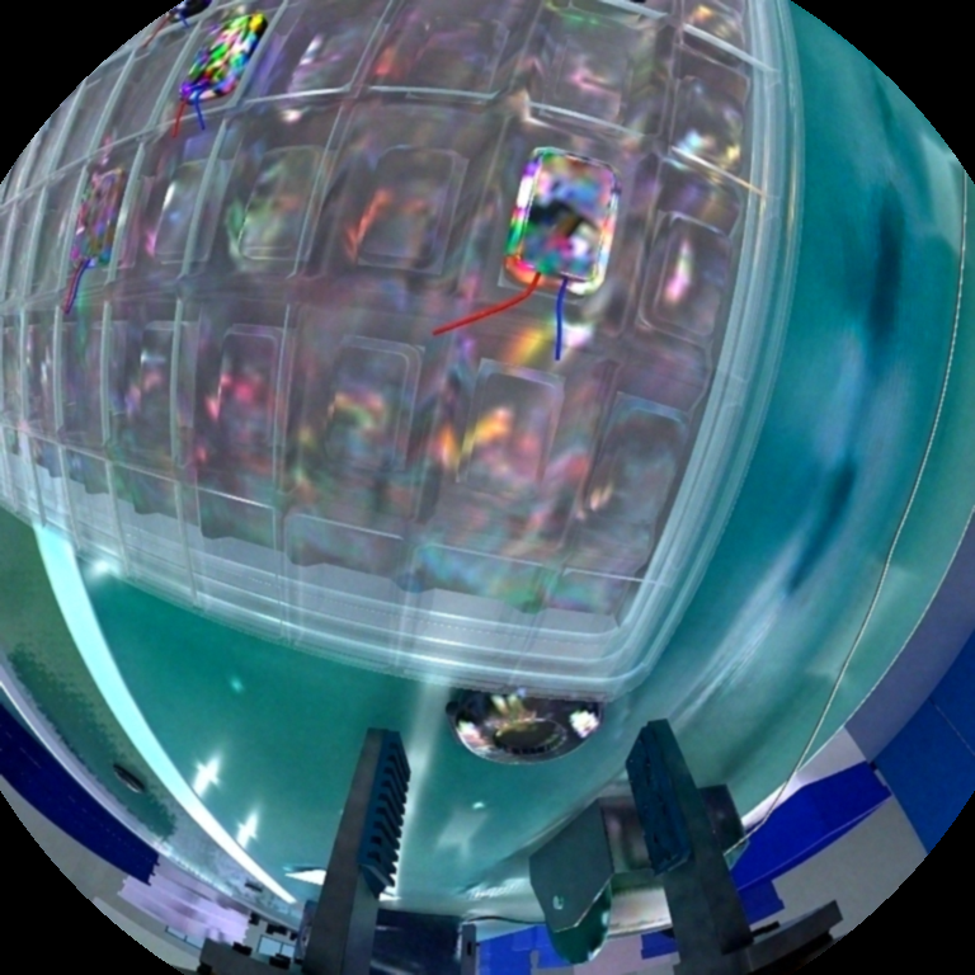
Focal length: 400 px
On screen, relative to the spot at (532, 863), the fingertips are higher.
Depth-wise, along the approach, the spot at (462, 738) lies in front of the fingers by 9mm.
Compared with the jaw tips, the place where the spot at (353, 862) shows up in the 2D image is lower.
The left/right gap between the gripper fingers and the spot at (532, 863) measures 19mm right.
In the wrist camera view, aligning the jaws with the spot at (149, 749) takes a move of 239mm left and 115mm down.
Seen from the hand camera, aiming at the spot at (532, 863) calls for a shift down.
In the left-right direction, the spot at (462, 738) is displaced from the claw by 17mm left.
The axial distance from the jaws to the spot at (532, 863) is 11mm.
